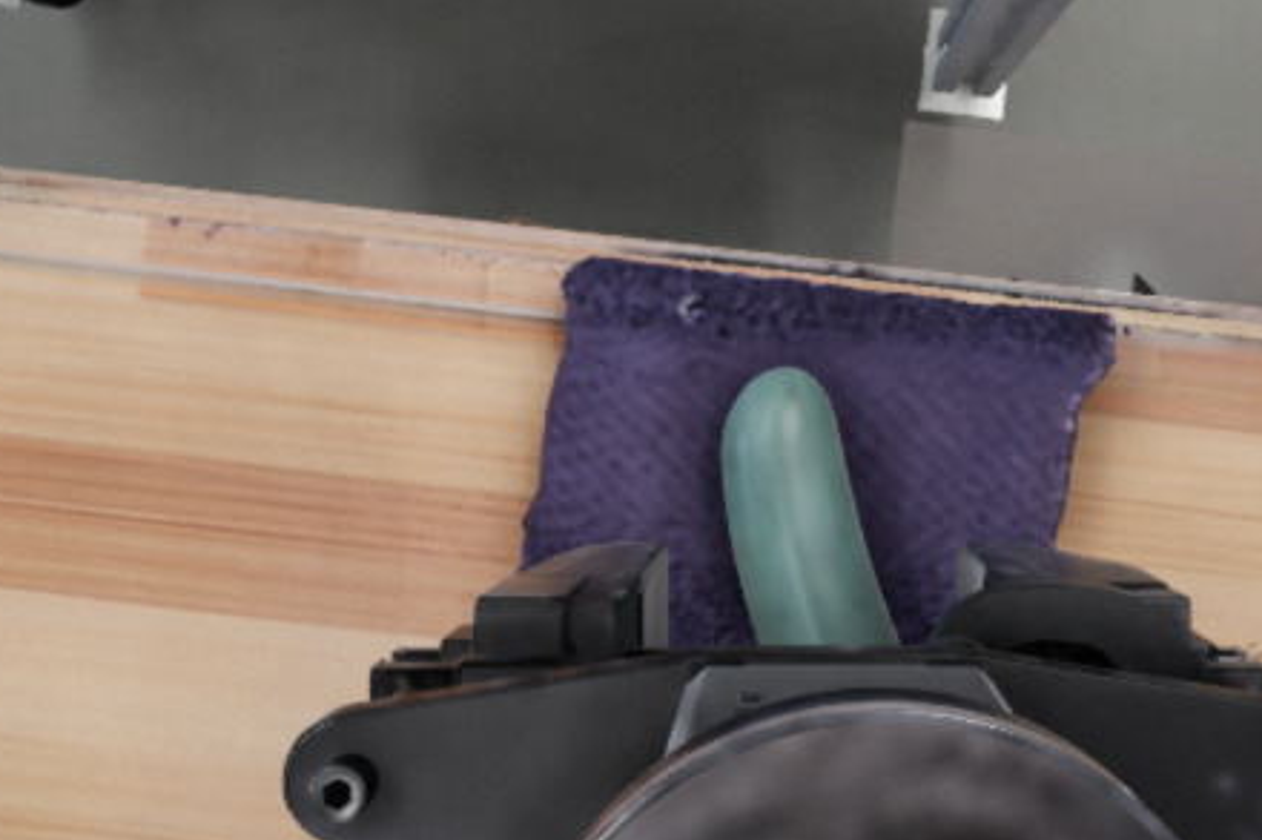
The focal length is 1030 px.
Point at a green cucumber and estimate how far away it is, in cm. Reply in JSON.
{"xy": [813, 520], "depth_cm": 17.5}
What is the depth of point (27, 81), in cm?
72.6
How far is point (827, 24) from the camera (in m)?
0.733
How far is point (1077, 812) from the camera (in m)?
0.051
